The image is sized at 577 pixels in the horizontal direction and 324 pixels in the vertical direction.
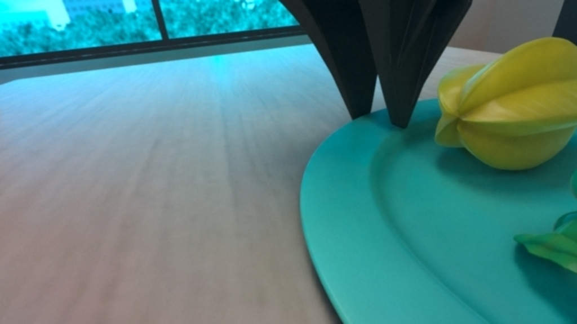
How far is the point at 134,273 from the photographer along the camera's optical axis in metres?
0.108

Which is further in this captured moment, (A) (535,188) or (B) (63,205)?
(B) (63,205)

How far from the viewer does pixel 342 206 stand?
11.1cm

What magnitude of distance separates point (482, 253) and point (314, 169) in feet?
0.240

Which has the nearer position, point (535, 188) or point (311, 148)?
point (535, 188)

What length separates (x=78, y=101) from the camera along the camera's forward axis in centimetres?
36.8

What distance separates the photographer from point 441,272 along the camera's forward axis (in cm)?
9.0

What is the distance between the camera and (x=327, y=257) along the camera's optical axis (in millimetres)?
88

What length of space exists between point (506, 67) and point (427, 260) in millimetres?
84

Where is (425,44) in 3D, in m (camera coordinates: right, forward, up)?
(0.080, 0.163, 0.069)

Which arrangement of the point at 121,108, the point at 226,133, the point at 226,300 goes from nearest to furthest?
1. the point at 226,300
2. the point at 226,133
3. the point at 121,108

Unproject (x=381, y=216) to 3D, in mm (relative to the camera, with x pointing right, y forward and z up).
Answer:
(35, 105, -21)

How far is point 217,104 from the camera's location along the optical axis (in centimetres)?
30.0

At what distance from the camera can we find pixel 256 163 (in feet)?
0.580

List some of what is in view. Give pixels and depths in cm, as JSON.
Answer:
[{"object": "yellow starfruit", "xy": [532, 100], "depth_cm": 10.9}]

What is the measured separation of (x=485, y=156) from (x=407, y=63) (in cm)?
6.8

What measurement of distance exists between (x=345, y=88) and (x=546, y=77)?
0.323ft

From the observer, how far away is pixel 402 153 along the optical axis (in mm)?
160
